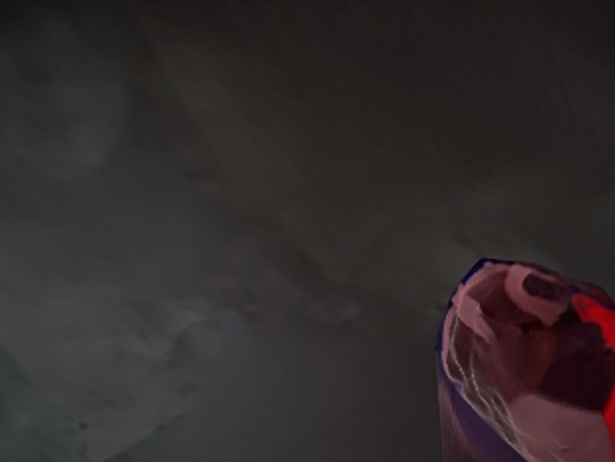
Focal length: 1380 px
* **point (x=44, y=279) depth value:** 2.17 meters
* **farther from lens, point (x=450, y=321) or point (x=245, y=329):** point (x=245, y=329)
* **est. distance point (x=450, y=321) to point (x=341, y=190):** 0.85 meters
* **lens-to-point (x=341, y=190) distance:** 2.24 meters
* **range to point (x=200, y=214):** 2.23 meters
